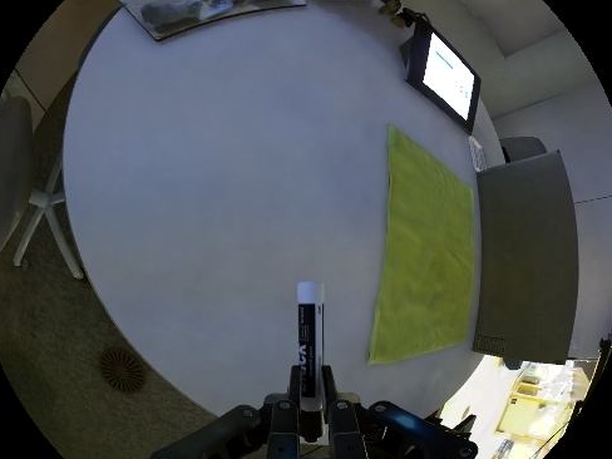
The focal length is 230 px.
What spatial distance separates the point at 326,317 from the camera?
238 millimetres

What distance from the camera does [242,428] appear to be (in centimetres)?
7.1

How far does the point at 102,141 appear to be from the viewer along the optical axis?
0.485 ft

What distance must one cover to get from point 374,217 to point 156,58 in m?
0.341

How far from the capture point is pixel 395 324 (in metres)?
0.279

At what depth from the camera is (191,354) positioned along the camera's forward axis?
0.171m

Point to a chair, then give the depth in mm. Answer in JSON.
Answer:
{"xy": [45, 202], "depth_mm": 423}

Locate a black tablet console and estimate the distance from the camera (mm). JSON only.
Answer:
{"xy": [445, 88], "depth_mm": 404}

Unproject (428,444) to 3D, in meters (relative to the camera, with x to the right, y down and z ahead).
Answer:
(0.049, 0.086, 0.053)

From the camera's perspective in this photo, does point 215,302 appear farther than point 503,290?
No

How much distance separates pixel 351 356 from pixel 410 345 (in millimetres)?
113

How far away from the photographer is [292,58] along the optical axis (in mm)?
257

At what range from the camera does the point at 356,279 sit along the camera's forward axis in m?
0.261

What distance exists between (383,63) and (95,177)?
1.637 feet

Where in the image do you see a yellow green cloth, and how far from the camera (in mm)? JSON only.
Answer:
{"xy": [438, 305], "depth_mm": 330}

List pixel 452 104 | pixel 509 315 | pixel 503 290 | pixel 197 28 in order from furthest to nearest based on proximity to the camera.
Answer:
pixel 452 104 > pixel 503 290 > pixel 509 315 > pixel 197 28

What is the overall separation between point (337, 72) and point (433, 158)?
0.767 ft

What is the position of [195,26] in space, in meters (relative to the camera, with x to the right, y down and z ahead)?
(-0.147, -0.270, 0.192)

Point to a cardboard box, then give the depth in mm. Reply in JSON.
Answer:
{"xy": [517, 256], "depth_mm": 362}

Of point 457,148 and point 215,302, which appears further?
point 457,148

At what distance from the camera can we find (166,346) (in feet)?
0.529
